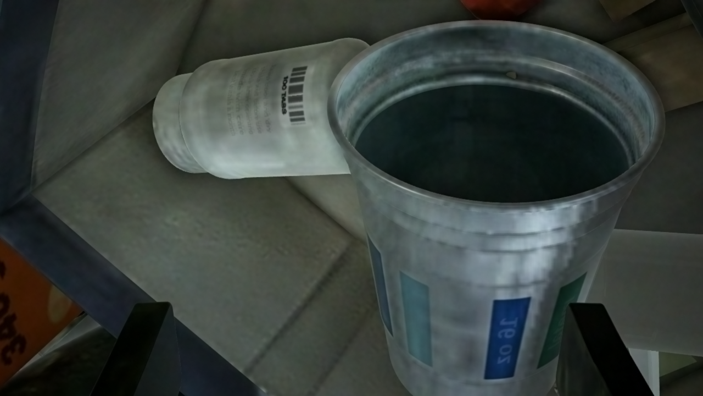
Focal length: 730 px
Operator: From where the camera stands, is pixel x=462, y=392 or pixel x=221, y=47 closer?
Robot: Pixel x=462, y=392.
Operator: Depth estimate for the striped cup at x=424, y=139, please.
Robot: 27.2 centimeters.
Operator: Pixel x=38, y=7 — depth?
Robot: 22.2 centimeters.
Operator: What's the z-distance of pixel x=624, y=390 from the camera?
Robot: 12.0 centimeters.
Operator: nearer the camera? pixel x=580, y=150 or pixel x=19, y=241
Robot: Pixel x=580, y=150.
Operator: Estimate how far from the lens pixel x=666, y=386 is.
Robot: 32.0 centimeters.
